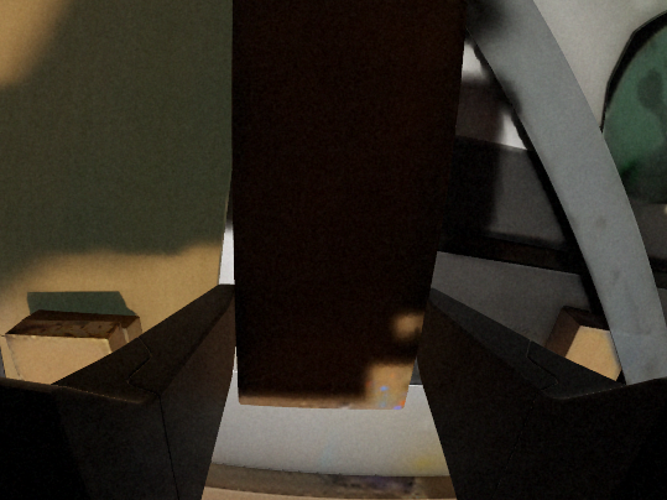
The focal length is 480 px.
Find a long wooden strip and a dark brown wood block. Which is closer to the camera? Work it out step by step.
Long wooden strip: at (228, 485), depth ≈ 22.0 cm
Dark brown wood block: at (319, 178), depth ≈ 8.9 cm
Comparison: 8.9 < 22.0
Closer to the camera: dark brown wood block
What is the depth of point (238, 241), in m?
0.094
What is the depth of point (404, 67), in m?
0.081
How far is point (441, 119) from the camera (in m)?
0.084
